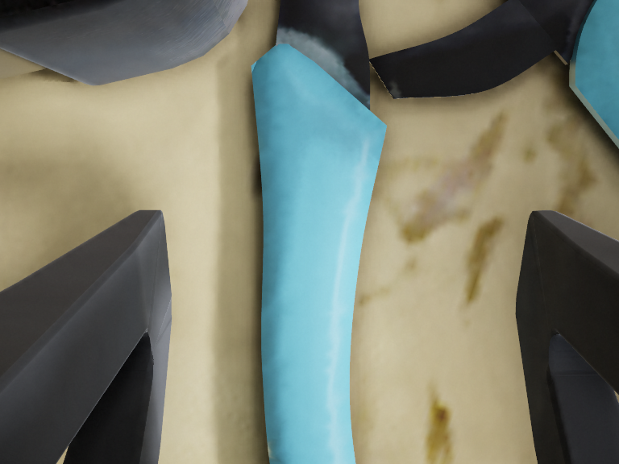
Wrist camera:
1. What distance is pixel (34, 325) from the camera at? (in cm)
Roughly 6.5 cm.
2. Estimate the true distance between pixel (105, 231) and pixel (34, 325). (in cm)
roughly 2.9 cm
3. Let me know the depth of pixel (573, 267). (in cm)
8.9 cm or so.
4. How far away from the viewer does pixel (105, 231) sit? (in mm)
About 94 mm from the camera.
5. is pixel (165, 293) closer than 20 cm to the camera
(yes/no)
Yes.
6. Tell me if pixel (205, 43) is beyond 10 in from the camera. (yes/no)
No.
